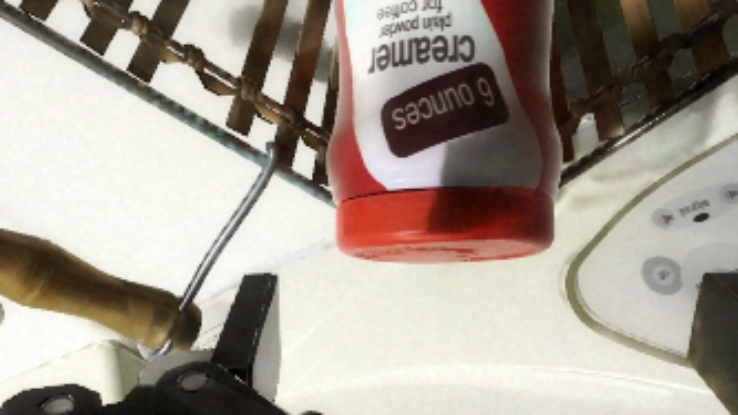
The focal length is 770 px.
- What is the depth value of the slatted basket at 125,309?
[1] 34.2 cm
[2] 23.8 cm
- [2]
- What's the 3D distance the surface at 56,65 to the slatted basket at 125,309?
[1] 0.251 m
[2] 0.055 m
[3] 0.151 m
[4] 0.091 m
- [3]
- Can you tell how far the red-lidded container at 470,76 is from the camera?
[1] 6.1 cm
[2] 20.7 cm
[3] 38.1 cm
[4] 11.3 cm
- [2]
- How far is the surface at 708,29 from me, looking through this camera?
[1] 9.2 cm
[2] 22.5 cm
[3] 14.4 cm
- [2]
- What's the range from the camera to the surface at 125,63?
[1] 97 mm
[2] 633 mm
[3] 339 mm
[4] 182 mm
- [3]
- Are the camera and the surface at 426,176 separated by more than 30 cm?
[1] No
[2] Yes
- [1]
